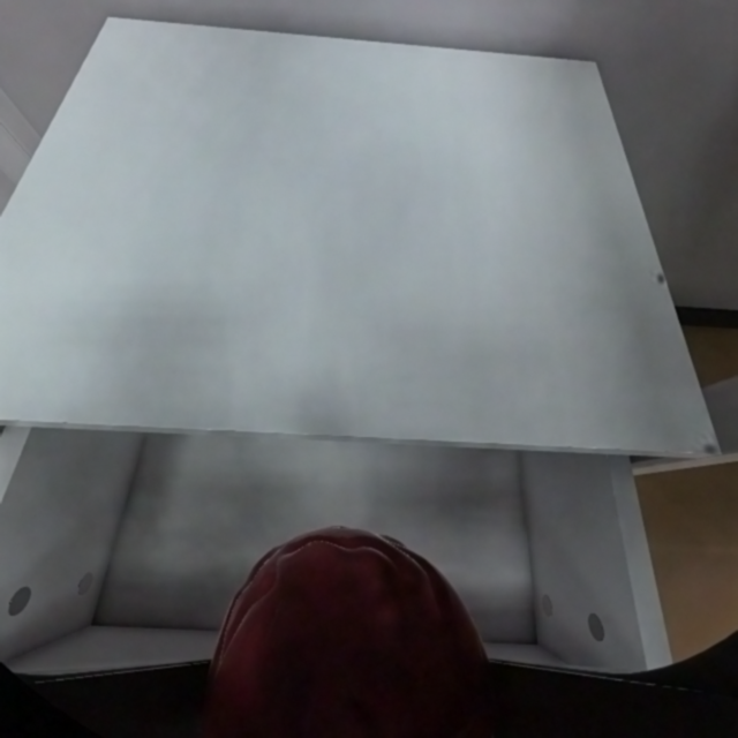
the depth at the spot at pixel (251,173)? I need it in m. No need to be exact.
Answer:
0.25 m.
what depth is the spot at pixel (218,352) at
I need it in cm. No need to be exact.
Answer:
20 cm.
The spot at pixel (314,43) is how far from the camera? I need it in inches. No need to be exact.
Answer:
12 in.
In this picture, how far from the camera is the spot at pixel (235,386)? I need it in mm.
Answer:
195 mm.
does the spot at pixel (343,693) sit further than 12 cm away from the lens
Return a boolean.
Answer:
False
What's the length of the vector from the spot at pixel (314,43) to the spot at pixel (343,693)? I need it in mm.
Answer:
419 mm.
